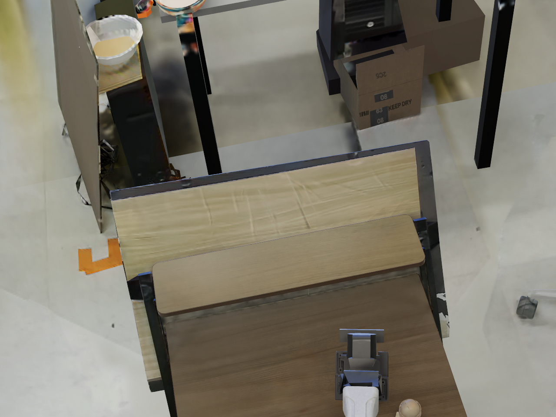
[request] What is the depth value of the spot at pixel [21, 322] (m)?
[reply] Roughly 3.17 m
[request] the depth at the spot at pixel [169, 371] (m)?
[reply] Roughly 2.32 m
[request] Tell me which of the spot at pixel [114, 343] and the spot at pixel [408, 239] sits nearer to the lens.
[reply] The spot at pixel [408, 239]
